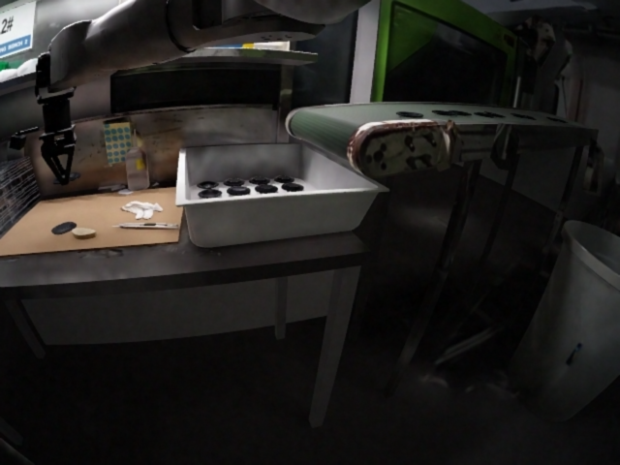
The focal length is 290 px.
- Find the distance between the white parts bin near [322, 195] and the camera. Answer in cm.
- ~51.7 cm.
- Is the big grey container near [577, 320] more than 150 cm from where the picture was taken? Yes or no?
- No.
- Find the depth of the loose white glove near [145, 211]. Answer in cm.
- ~59.7 cm.
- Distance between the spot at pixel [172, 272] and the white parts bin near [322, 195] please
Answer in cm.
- ~28.7 cm.
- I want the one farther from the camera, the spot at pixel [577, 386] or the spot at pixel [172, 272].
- The spot at pixel [577, 386].
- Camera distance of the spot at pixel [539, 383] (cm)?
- ~83.7 cm.
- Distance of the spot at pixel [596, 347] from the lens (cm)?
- ~61.4 cm.
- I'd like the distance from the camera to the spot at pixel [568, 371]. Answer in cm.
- ~71.4 cm.
